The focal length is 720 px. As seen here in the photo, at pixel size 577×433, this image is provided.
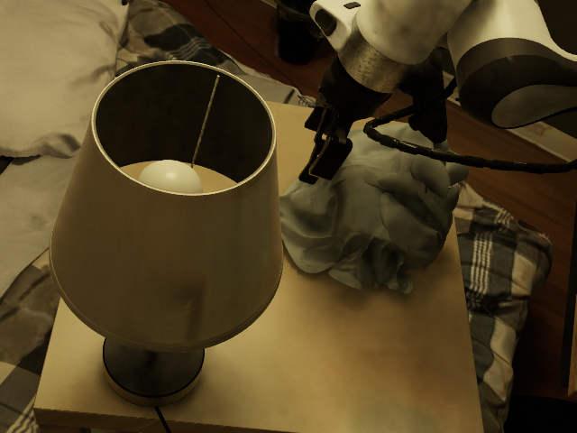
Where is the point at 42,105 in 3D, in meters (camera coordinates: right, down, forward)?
(-0.513, -0.231, 1.502)

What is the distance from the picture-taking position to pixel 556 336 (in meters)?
2.374

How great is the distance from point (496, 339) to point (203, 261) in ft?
3.513

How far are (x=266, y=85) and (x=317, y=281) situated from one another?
0.850 metres

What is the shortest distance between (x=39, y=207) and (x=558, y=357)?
5.569 ft

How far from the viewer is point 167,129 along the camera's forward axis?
2.310ft

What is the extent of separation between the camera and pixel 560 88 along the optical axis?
67.1 cm

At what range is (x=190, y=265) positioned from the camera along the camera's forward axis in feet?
1.863

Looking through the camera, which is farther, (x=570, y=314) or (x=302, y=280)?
(x=570, y=314)

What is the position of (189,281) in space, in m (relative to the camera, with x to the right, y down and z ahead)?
(-0.080, 0.053, 0.579)

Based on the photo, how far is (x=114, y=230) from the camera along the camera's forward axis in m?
0.555

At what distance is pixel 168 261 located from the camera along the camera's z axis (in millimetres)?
561

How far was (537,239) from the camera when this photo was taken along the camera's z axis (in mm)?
1706

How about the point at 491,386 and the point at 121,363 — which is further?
the point at 491,386

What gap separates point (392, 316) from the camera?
0.983m

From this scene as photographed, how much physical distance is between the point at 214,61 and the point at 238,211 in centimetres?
126.5

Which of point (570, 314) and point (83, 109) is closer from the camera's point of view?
point (570, 314)
